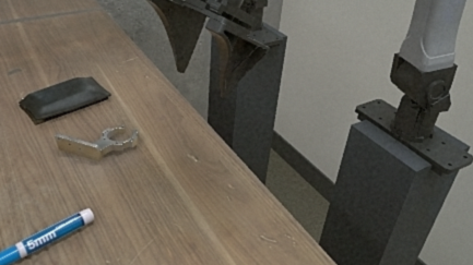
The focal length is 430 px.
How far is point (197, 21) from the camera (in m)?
0.544
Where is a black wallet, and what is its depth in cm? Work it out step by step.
Location: (50, 109)
Endpoints: (24, 112), (100, 85)
Span in the image = √((100 − 24)² + (112 − 85)²) = 81 px
True span ≈ 14.0 cm
Distance from the camera = focal length × true span ÷ span in the image = 430 × 14.0 ÷ 81 = 74.3 cm
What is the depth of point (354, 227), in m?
0.826
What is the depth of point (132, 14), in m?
1.474
